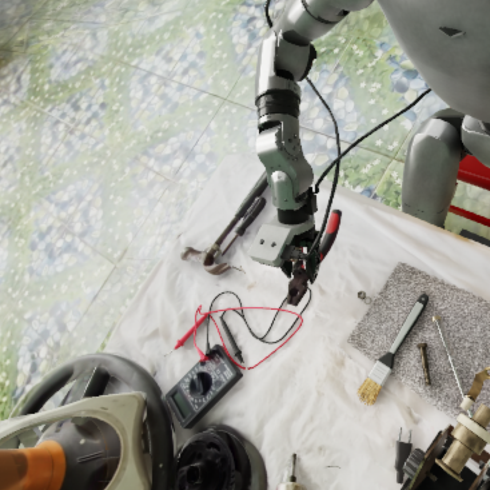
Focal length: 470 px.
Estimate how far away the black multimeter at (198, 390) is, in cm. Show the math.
Real size ≈ 13.2 cm
Edges: (174, 414), (230, 359)
Size in pixels = √((230 − 174)² + (414 − 359)²) = 78 px
Distance = focal length × real size ÷ size in pixels = 470 × 13.2 ÷ 78 = 79.5 cm
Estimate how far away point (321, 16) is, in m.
0.569
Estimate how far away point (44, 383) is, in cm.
93.2
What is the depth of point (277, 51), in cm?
64.6
